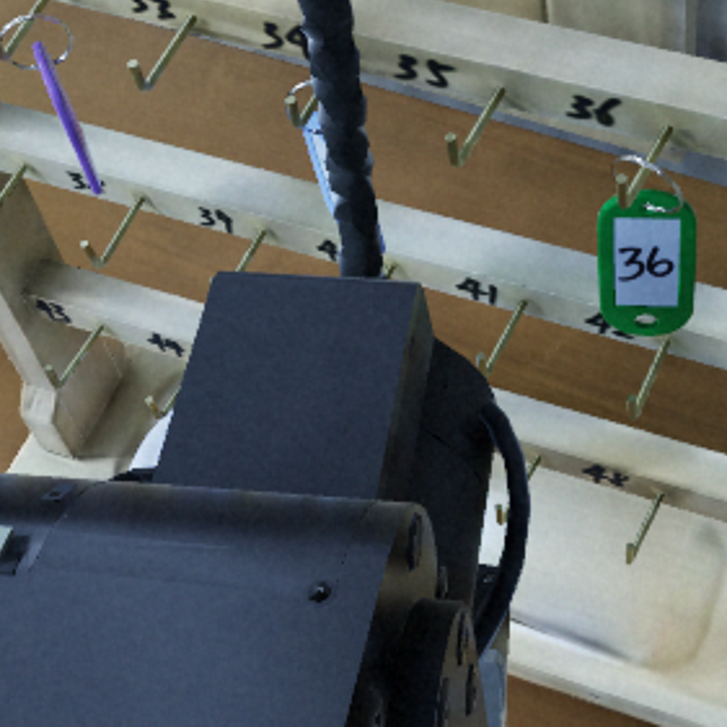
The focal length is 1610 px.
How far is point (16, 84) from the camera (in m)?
0.755
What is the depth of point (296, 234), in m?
0.446
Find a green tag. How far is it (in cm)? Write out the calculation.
Position in the image: (642, 257)
Opposite edges: (598, 245), (695, 245)
Size in the image = 695 − 598 = 97 px
Physical size ≈ 2.2 cm
Distance = focal length × physical size / size in the image = 1610 × 2.2 / 97 = 36.5 cm
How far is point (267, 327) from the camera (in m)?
0.268
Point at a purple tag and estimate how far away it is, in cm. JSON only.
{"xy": [53, 89], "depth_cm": 39.2}
